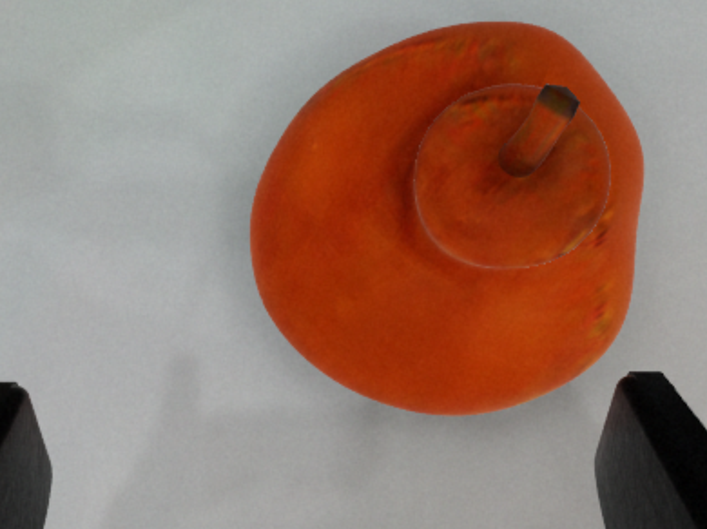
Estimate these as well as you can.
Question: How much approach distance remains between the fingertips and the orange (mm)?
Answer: 43 mm.

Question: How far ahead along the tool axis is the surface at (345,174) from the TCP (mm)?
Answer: 63 mm.

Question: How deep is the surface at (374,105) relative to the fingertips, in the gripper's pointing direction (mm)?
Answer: 74 mm.

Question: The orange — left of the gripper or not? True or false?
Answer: False.

